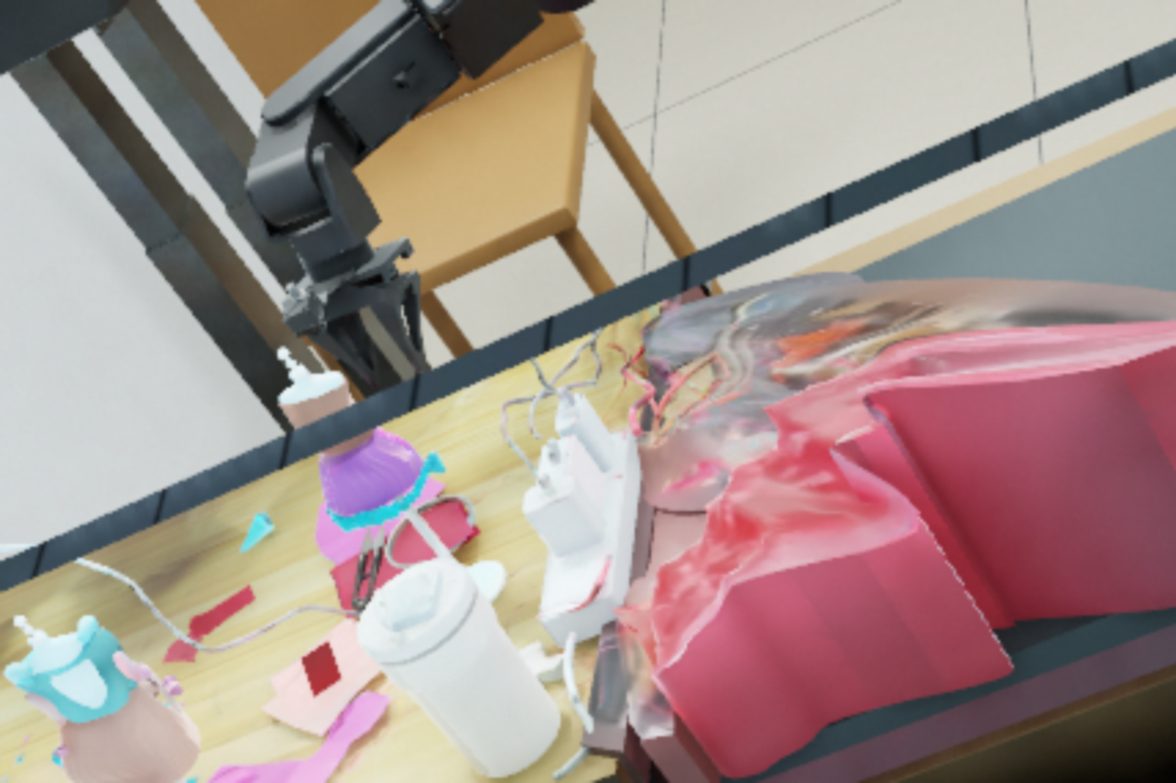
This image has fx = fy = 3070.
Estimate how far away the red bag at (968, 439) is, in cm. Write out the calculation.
True span ≈ 21.4 cm
Edges: (930, 335), (1034, 617)
Span in the image = √((1034 − 930)² + (617 − 335)²) = 301 px
Depth = focal length × true span ÷ span in the image = 3070 × 21.4 ÷ 301 = 218.3 cm
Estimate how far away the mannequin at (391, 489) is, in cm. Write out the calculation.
True span ≈ 6.9 cm
Edges: (383, 524), (405, 439)
Span in the image = √((405 − 383)² + (524 − 439)²) = 88 px
Depth = focal length × true span ÷ span in the image = 3070 × 6.9 ÷ 88 = 240.7 cm
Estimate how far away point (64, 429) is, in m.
3.931
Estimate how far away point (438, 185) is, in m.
3.733
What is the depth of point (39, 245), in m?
4.036
